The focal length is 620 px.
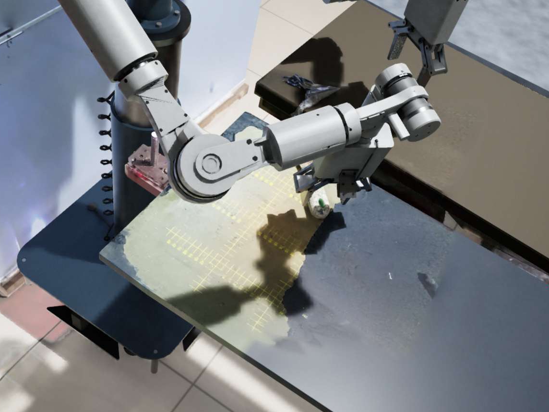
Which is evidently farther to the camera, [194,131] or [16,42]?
[16,42]

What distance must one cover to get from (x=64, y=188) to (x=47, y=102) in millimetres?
372

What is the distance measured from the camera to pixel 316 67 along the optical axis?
1327 mm

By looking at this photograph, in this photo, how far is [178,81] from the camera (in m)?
1.301

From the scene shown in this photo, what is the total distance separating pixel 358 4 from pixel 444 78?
29.7 centimetres

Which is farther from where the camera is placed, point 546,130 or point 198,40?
point 198,40

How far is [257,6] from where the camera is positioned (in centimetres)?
233.2

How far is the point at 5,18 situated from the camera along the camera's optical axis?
129.3 cm

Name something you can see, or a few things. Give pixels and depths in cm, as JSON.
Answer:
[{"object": "clear plastic bag", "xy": [315, 97], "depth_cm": 124.8}]

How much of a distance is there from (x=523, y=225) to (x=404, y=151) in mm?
258

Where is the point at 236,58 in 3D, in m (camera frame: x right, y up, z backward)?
(-0.149, 0.576, -2.431)

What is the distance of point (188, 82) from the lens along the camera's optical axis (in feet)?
7.187

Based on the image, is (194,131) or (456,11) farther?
(456,11)

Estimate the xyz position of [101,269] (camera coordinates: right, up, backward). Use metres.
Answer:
(-0.485, -0.179, -1.733)

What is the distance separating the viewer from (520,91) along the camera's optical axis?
140.8cm

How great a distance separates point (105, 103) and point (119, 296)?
561mm

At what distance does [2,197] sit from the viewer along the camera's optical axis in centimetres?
162.7

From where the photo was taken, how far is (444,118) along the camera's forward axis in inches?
51.15
